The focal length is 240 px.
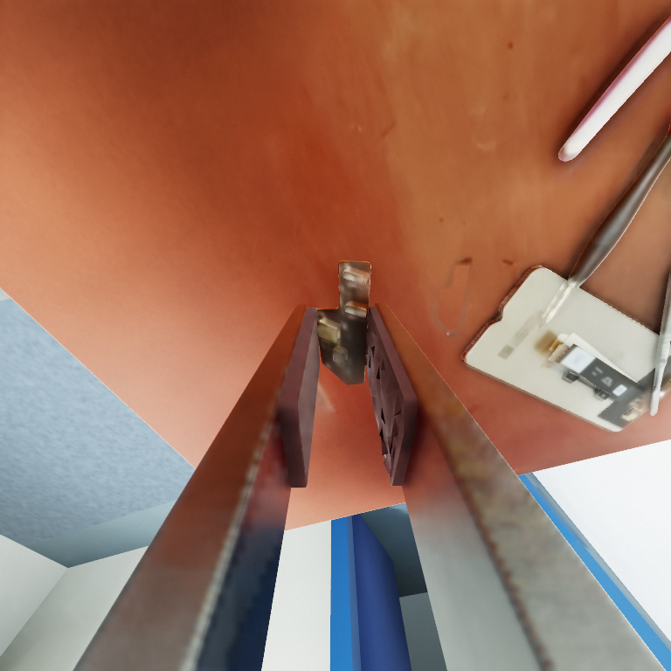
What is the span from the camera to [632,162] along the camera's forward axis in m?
0.12

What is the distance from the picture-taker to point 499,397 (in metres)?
0.18

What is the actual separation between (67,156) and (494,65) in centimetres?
20.5

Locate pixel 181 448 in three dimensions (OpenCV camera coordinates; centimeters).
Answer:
(-13.5, 9.9, 20.7)

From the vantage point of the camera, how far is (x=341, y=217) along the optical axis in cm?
12.9

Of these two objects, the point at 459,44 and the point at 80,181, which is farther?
the point at 80,181

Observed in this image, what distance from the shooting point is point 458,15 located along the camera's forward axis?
97 millimetres

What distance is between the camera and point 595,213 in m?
0.13

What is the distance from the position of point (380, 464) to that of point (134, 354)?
0.22 meters

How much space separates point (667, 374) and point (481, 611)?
0.27 metres

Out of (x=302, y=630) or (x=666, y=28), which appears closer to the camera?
(x=666, y=28)

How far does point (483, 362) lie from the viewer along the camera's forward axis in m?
0.17

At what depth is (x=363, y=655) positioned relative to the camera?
3.163 feet

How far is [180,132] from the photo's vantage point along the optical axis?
113 millimetres

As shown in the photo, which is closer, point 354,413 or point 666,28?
point 666,28

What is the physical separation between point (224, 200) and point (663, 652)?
4.867 feet

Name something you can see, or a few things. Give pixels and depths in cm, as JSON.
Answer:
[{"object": "small black screwdriver", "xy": [626, 212], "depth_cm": 12.0}, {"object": "pink toothbrush", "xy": [621, 91], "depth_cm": 10.0}]

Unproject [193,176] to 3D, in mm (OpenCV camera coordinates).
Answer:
(-72, -81, 121)
